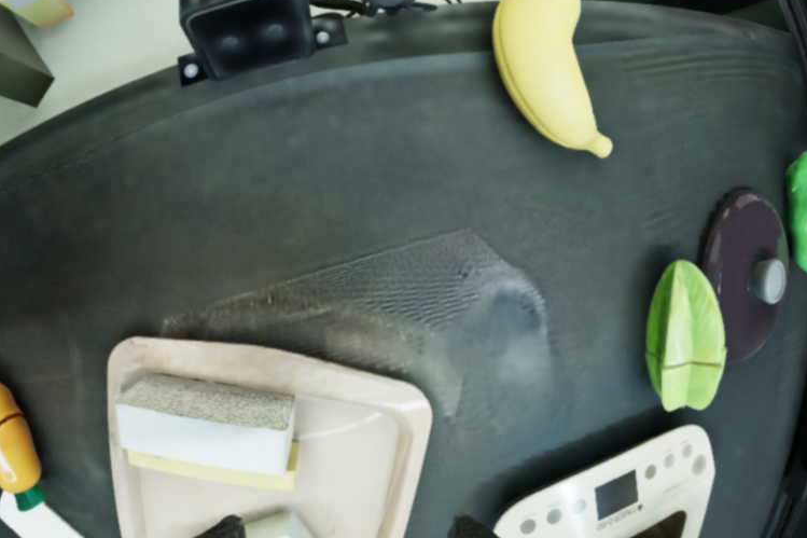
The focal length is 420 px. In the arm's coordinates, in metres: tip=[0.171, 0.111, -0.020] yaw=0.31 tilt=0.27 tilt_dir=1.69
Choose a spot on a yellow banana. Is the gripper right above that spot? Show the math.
Yellow banana: pixel (544, 64)
Spot straight below the gripper: (342, 413)
Offset right in the picture ≈ 0.079 m
Offset up in the picture ≈ 0.149 m
Picture right, in the arm's axes = (cos(yaw), sin(yaw)) = (cos(0.31), sin(0.31)) = (0.952, 0.305)
Picture up, in the arm's axes = (-sin(yaw), cos(yaw)) = (-0.305, 0.952)
Move = offset right * picture right + offset up * picture up = 0.079 * (0.952, 0.305) + 0.149 * (-0.305, 0.952) = (0.030, 0.166) m
Target = tip + move = (0.171, 0.111) + (0.030, 0.166) = (0.201, 0.277) m
Length of the move = sqrt(0.030^2 + 0.166^2) = 0.169 m
Lined up (within 0.02 m)? 0.169 >= 0.02, so no
